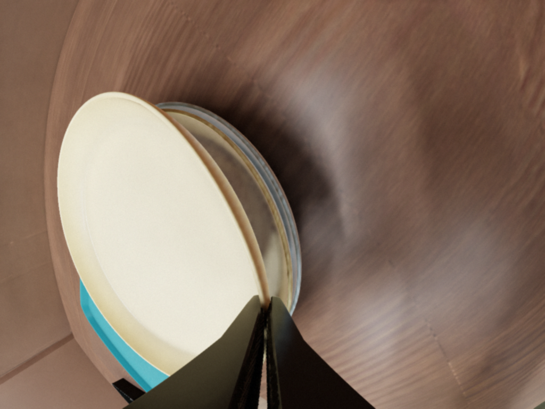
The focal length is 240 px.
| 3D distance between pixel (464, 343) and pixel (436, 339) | 0.9 in |
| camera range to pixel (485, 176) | 3.4 in |
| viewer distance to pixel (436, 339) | 4.5 in |
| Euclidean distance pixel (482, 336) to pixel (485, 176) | 4.2 in |
